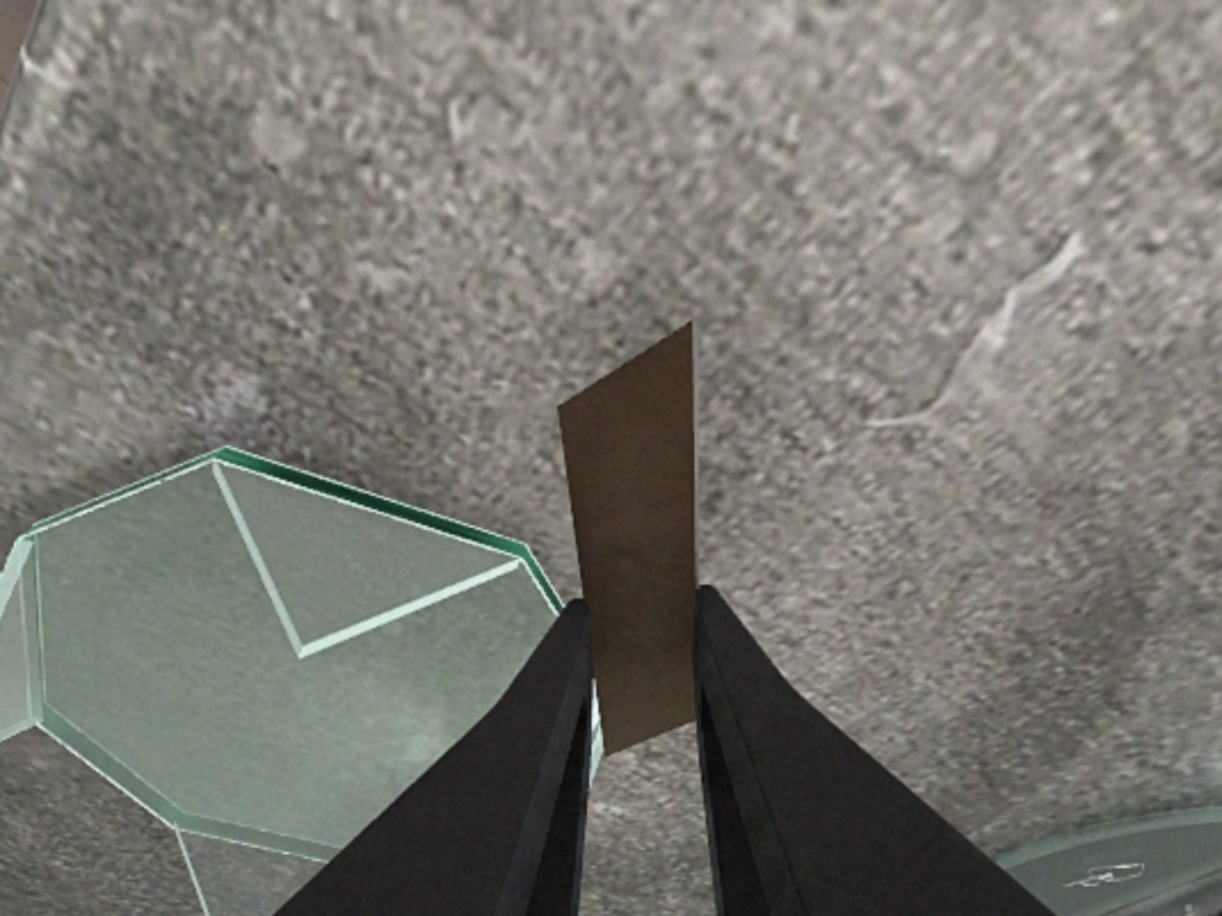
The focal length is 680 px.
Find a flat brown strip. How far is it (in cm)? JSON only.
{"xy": [620, 508], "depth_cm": 9.7}
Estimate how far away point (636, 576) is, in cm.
10.4
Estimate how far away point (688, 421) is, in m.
0.089
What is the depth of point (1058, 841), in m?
0.210
